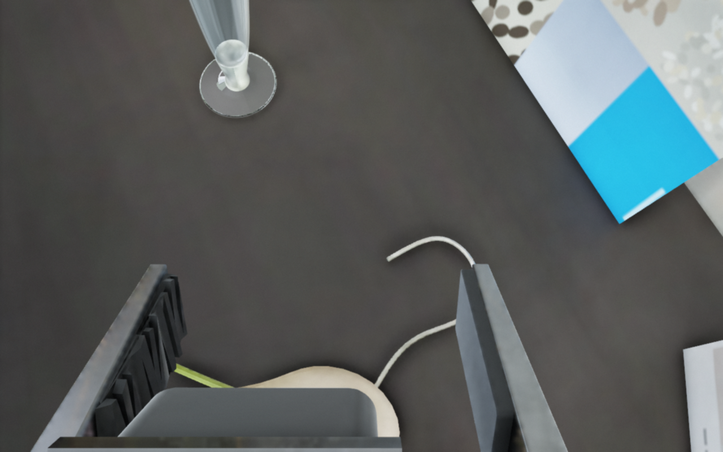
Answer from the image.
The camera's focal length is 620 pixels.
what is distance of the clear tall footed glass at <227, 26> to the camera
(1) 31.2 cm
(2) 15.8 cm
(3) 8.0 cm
1

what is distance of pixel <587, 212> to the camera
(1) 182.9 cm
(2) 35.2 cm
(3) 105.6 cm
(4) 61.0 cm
2

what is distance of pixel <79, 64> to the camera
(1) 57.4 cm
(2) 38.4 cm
2

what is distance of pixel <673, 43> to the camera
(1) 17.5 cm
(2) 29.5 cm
2

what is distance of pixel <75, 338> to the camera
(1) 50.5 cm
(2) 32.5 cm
2

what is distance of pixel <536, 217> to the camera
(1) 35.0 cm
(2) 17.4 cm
1

